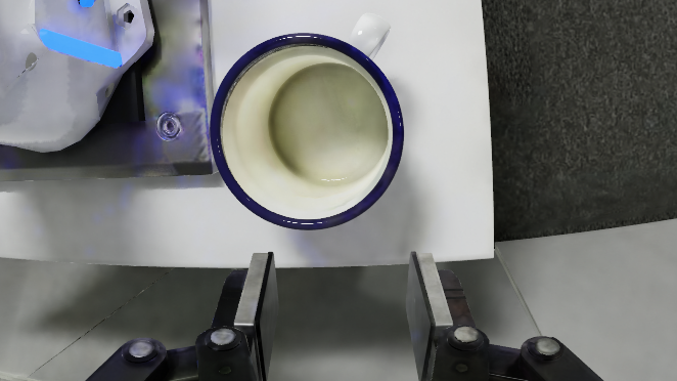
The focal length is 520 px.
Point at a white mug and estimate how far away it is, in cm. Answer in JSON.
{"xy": [306, 150], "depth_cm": 32.5}
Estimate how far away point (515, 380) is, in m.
0.103
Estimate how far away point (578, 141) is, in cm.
101.2
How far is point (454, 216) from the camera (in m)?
0.321
